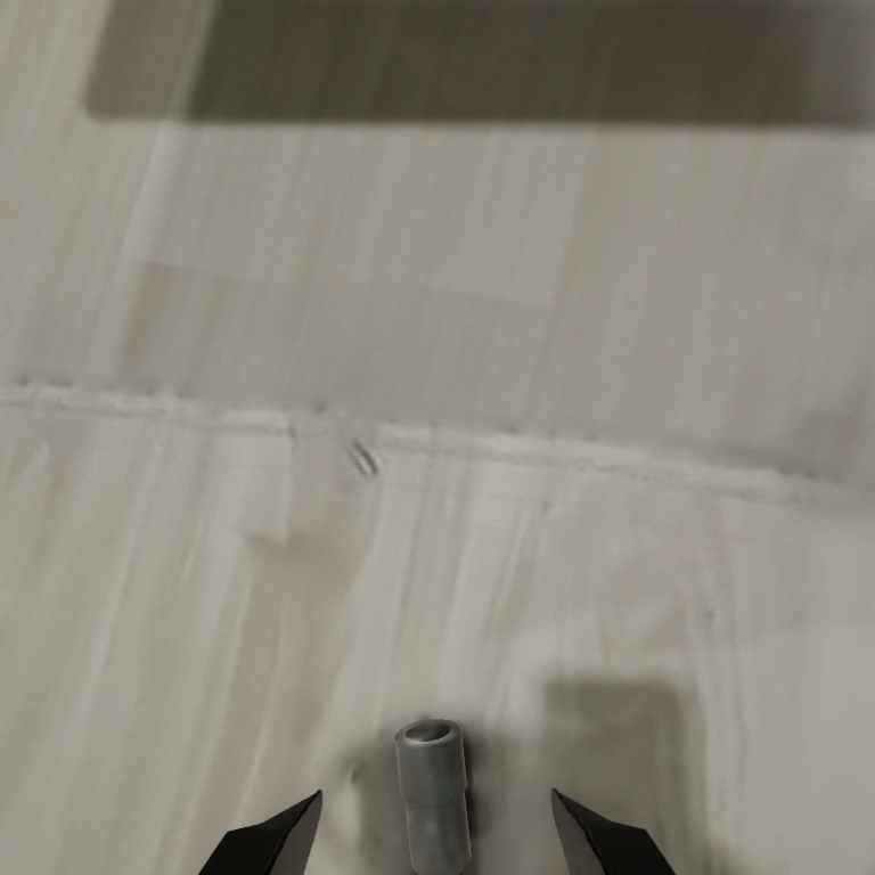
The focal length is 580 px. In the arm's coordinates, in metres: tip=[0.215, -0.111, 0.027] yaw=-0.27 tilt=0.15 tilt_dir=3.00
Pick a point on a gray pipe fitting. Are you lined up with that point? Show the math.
Gray pipe fitting: at (432, 825)
Going straight down, the gripper lands at: (465, 704)
Gap right in the image ≈ -0.008 m
Gap up in the image ≈ -0.030 m
Image right, in the arm's axes = (cos(yaw), sin(yaw)) = (cos(-0.27), sin(-0.27)) = (0.964, -0.267)
Image up, in the arm's axes = (-sin(yaw), cos(yaw)) = (0.267, 0.964)
Move = gap right * image right + gap up * image up = -0.008 * (0.964, -0.267) + (-0.030) * (0.267, 0.964) = (-0.016, -0.027) m
New position = tip + move = (0.215, -0.111) + (-0.016, -0.027) = (0.199, -0.138) m
Distance to move = sqrt((-0.016)^2 + (-0.027)^2) = 0.031 m
Lined up (within 0.02 m)? 0.031 >= 0.02, so no
